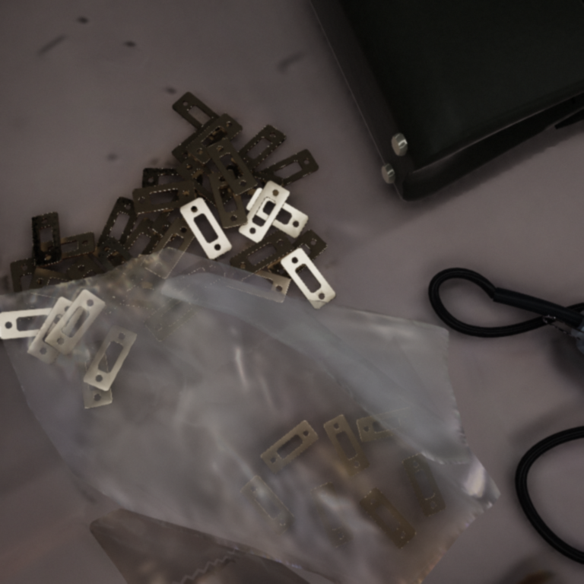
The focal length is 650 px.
Does the metal plate near (199, 188) sit beyond the 23cm mark from the camera?
Answer: Yes.
Does the surface at (550, 87) sit beyond the 69cm mark from the camera?
Answer: No.
Does the surface at (322, 66) sit beyond the 57cm mark from the camera?
Answer: No.
Does the surface at (213, 166) sit beyond the 25cm mark from the camera?
Answer: Yes.
Does the surface at (442, 290) sit beyond the 20cm mark from the camera?
Answer: Yes.
Does the surface at (153, 169) sit beyond the 90cm mark from the camera?
Answer: No.
Estimate the distance from the camera to the surface at (53, 173).
Answer: It's 40.6cm away.
From where this photo was taken, how far away is the surface at (526, 209)?
Answer: It's about 41.2cm away.
